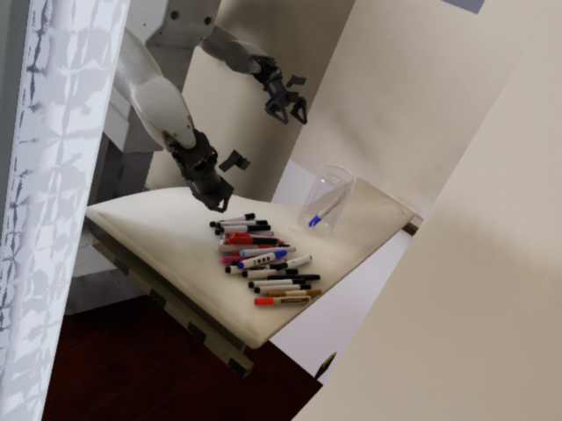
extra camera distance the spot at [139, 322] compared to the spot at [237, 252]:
0.92 metres
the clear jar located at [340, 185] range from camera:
1.28 metres
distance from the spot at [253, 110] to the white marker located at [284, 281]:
1.04 metres
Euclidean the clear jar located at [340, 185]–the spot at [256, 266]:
0.31 metres
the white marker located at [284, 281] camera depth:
1.13 metres
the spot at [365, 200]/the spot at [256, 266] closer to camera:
The spot at [256, 266]
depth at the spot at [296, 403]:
2.02 metres
